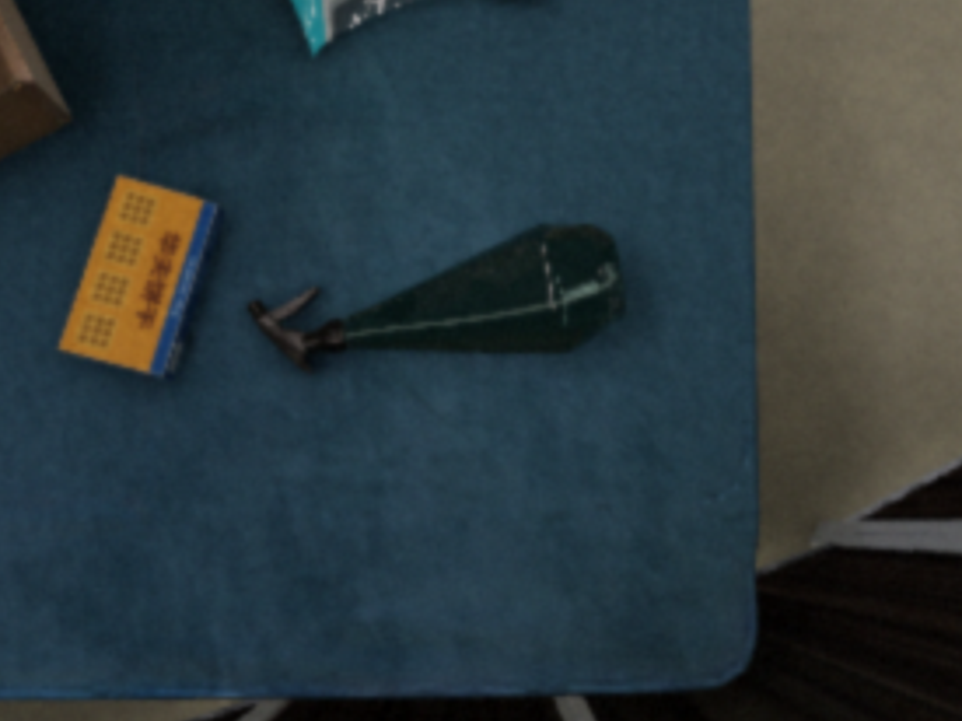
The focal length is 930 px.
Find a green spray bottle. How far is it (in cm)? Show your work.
Position in the image: (582, 288)
Opposite edges: (290, 359), (622, 270)
Span in the image = √((622 − 290)² + (359 − 270)²) = 344 px
True span ≈ 28.9 cm
Depth = focal length × true span / span in the image = 930 × 28.9 / 344 = 78.1 cm
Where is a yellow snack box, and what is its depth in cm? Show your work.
Position in the image: (124, 288)
Opposite edges: (115, 364), (171, 189)
Span in the image = √((171 − 115)² + (364 − 189)²) = 184 px
True span ≈ 16.0 cm
Depth = focal length × true span / span in the image = 930 × 16.0 / 184 = 80.9 cm
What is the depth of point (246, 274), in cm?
82.7
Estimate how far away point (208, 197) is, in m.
0.83
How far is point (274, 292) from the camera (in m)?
0.82
